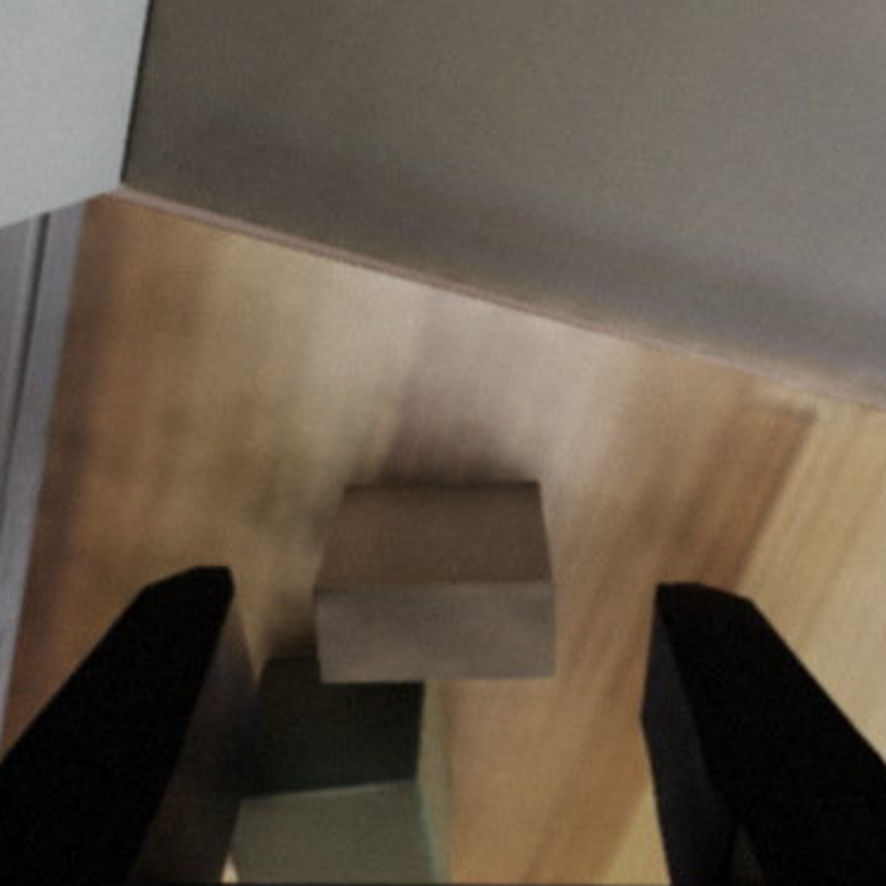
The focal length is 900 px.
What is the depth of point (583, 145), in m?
0.121
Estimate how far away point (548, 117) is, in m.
0.120
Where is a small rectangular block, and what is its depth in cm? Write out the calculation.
Location: (392, 546)
Edges: (315, 581), (553, 581)
Span in pixels = 553 − 315 = 238 px
Physical span ≈ 2.9 cm
Distance from the camera = focal length × physical span / span in pixels = 900 × 2.9 / 238 = 11.0 cm
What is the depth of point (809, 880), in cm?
7.3
